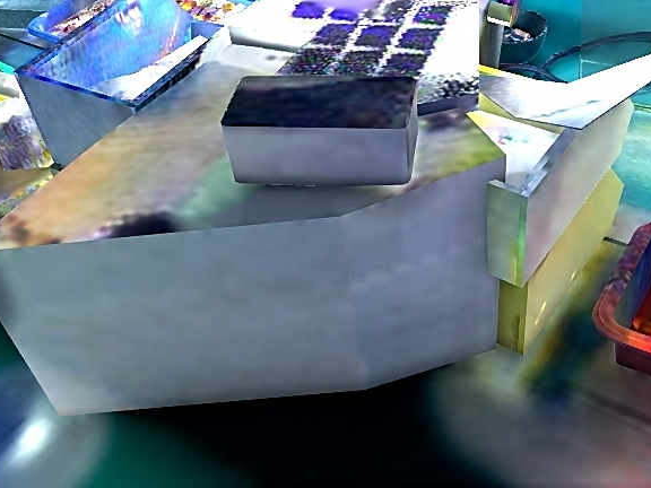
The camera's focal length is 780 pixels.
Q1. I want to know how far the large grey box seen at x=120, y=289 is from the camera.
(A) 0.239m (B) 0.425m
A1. B

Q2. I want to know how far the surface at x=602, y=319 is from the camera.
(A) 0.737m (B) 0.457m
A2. B

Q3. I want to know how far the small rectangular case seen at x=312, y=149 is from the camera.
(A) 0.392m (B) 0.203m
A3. A

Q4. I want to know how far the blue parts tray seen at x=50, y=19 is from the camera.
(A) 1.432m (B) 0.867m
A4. B

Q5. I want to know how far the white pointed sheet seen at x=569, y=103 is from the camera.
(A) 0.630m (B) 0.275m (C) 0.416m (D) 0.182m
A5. C

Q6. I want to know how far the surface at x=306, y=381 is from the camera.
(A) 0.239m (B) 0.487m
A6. B

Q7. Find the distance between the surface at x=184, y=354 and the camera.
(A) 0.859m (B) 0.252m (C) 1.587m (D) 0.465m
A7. D

